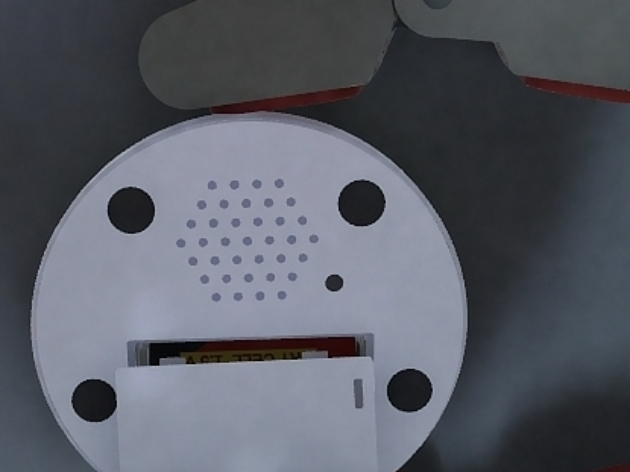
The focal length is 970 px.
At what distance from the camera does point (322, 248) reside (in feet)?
0.633

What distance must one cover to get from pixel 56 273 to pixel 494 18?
0.097 metres

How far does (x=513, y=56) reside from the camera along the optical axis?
0.177 metres

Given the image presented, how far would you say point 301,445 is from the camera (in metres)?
0.188

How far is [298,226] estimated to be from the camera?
0.192 m

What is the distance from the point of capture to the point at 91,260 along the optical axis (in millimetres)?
190

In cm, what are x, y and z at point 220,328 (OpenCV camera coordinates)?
(-1.9, 1.9, 19.5)

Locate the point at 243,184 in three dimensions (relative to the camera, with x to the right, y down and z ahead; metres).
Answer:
(-0.014, -0.010, 0.189)

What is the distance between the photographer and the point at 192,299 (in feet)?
0.634

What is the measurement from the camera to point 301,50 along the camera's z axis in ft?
0.599

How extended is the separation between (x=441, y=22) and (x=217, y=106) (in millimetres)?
46

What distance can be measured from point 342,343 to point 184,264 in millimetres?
37

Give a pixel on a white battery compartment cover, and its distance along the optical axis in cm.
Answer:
(316, 407), 18.9 cm

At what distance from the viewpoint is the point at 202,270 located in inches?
7.56

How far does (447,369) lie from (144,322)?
6.3cm
